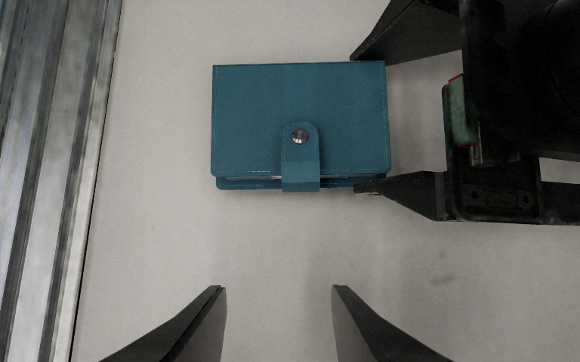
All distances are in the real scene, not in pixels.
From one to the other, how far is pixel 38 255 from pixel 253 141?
168 millimetres

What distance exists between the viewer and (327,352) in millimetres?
248

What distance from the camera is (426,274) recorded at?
0.841ft

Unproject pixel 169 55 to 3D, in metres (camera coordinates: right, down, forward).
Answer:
(-0.088, -0.091, 0.285)

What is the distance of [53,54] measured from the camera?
0.297 m

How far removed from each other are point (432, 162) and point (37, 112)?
0.283m

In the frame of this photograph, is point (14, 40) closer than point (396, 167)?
No

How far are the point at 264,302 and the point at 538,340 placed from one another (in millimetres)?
176

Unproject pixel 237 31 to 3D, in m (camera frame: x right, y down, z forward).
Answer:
(-0.039, -0.110, 0.288)

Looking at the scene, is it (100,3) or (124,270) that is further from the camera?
(100,3)

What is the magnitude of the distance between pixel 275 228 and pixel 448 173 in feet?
0.423

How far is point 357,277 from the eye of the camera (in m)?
0.256

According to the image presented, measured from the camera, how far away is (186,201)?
0.266 m

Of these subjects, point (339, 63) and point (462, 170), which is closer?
point (462, 170)

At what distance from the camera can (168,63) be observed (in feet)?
0.931

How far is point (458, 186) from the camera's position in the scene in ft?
0.527

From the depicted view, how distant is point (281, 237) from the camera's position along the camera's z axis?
0.857 ft
